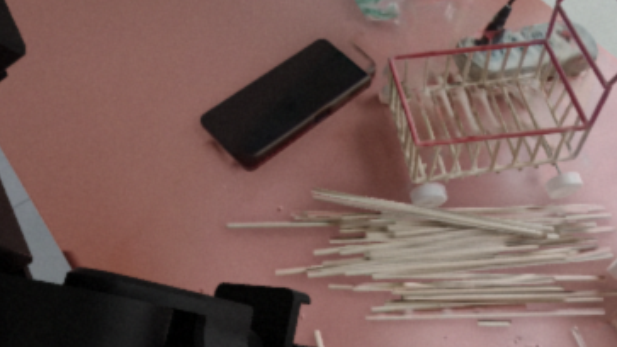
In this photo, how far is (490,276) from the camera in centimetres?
50.0

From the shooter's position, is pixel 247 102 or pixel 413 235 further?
pixel 247 102

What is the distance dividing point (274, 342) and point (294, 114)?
30.2cm

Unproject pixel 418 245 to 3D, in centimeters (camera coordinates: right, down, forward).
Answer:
(9.2, 6.0, 50.6)

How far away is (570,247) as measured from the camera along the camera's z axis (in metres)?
0.515

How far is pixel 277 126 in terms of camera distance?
566 mm

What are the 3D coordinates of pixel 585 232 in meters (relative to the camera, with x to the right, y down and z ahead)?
(0.241, 0.051, 0.524)

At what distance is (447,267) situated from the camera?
496 mm

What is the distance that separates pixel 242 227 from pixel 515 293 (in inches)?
9.10

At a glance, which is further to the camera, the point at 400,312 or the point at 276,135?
the point at 276,135

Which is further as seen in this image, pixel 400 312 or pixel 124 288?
pixel 400 312

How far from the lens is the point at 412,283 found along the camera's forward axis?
19.39 inches

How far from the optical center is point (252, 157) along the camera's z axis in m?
0.549

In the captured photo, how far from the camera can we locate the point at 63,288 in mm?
249

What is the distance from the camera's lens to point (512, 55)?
1.843ft

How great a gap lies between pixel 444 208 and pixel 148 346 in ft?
1.065

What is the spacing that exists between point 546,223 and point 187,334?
0.356 meters
